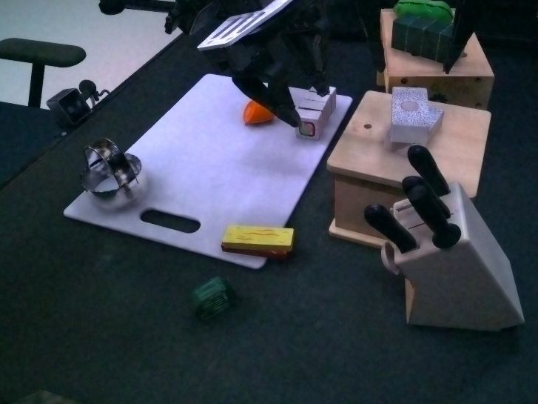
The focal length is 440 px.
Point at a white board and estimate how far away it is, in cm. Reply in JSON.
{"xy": [210, 171], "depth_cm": 59.9}
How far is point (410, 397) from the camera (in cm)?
38.7
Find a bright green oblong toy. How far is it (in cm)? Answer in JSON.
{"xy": [419, 1], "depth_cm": 63.0}
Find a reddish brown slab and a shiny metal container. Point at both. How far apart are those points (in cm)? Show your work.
Reddish brown slab: at (277, 254), depth ≈ 48.3 cm
Shiny metal container: at (122, 168), depth ≈ 52.6 cm
Offset in the image plane ≈ 21.4 cm
Depth offset = 52.6 − 48.3 = 4.3 cm
Distance = √(offset in the image plane² + depth offset²) = √(21.4² + 4.3²) = 21.8 cm
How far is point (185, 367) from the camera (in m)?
0.410
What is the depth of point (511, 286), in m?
0.418
